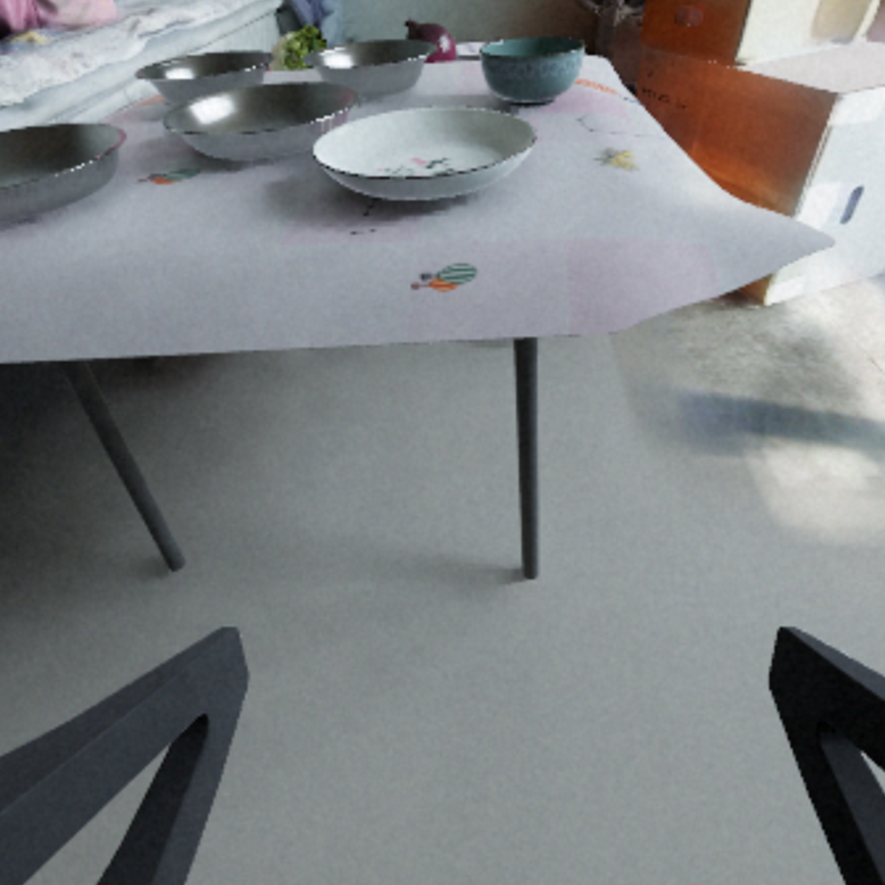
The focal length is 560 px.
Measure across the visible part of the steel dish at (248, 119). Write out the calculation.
True size ~ 15.8 cm
Opposite edges: (171, 131), (350, 111)
Size in pixels = sqrt((350 - 171)**2 + (131 - 111)**2) = 180 px
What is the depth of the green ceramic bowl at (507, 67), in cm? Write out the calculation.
True size ~ 9.9 cm
Opposite edges: (482, 72), (578, 72)
Size in pixels = 578 - 482 = 96 px
Depth = focal length * true size / size in pixels = 560 * 9.9 / 96 = 57.8 cm
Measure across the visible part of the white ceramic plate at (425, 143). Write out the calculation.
True size ~ 16.7 cm
Opposite edges: (314, 154), (526, 154)
Size in pixels = 526 - 314 = 212 px
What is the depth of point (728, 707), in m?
0.571
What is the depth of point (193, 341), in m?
0.346
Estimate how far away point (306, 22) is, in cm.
161.1
